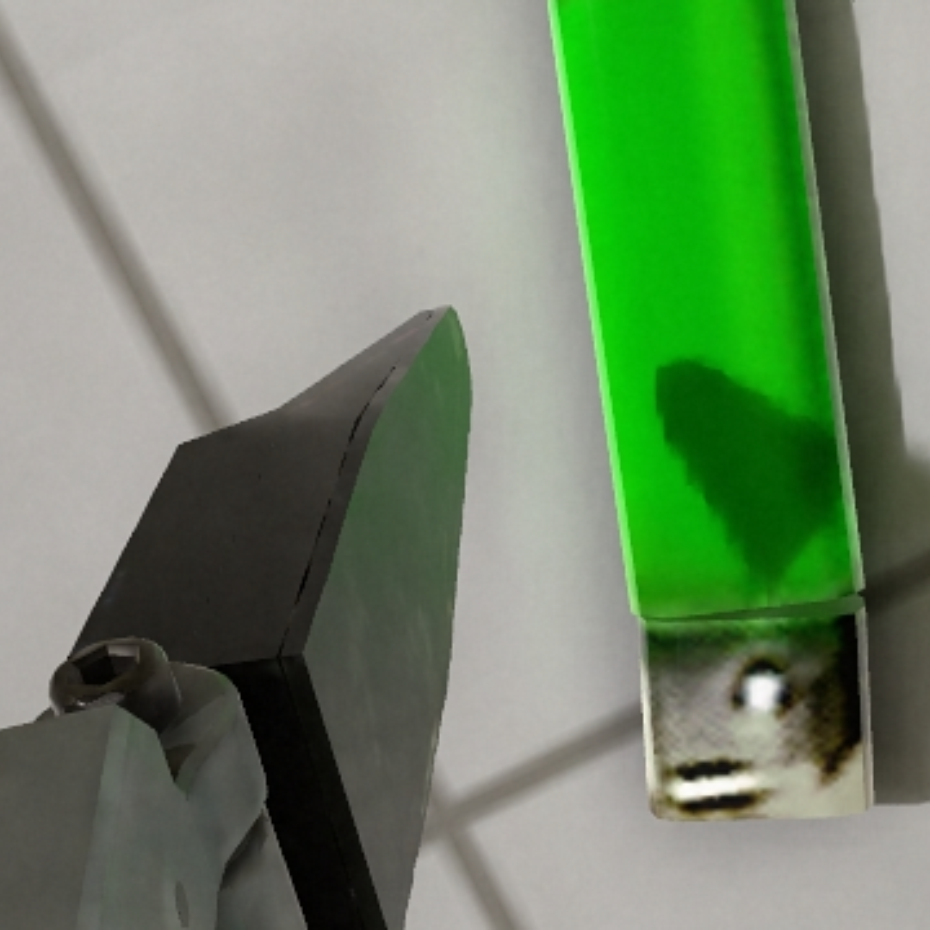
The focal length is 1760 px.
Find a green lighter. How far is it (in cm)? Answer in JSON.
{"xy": [698, 207], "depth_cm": 16.3}
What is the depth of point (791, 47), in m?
0.16
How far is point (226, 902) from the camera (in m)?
0.08
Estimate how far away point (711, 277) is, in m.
0.16
